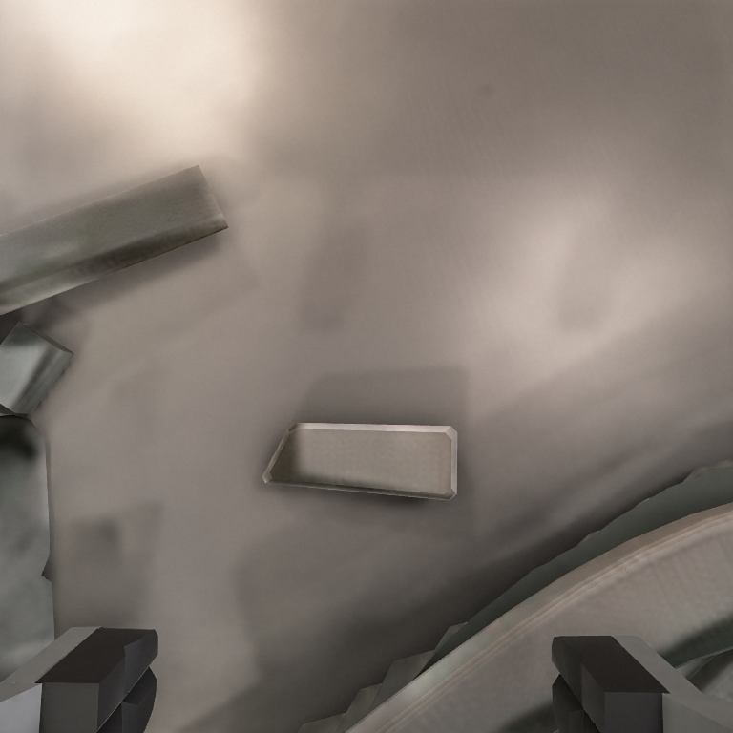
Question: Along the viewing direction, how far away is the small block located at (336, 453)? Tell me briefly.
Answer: Estimated at 12.4 centimetres.

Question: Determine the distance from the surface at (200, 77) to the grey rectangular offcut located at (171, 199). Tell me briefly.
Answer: Around 5.9 centimetres, point to point.

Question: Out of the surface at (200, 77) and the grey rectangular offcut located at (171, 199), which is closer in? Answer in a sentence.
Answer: The grey rectangular offcut located at (171, 199) is nearer.

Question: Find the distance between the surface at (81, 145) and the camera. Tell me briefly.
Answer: 15.2 centimetres from the camera.

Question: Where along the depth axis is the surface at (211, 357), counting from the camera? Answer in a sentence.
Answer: That's 14.1 centimetres.

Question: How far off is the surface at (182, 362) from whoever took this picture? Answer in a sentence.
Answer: The camera is 14.1 centimetres from the surface at (182, 362).

